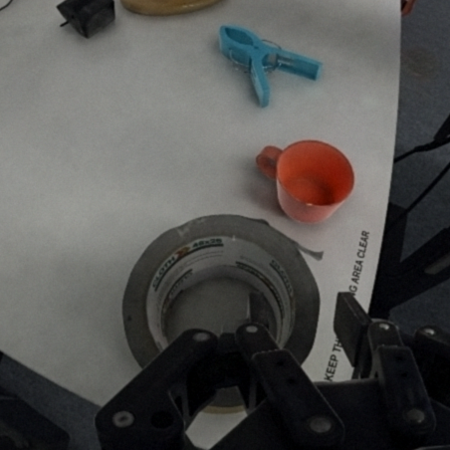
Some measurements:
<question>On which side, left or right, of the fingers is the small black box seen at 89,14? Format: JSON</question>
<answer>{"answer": "left"}</answer>
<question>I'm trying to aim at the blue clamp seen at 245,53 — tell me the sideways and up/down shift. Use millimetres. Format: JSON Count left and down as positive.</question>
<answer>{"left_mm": 21, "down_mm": -181}</answer>
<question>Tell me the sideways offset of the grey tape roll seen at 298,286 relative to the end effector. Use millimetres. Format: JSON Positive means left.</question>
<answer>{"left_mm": -1}</answer>
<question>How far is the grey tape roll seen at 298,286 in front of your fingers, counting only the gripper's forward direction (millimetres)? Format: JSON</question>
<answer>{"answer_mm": 8}</answer>
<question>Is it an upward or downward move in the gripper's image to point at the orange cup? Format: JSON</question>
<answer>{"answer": "up"}</answer>
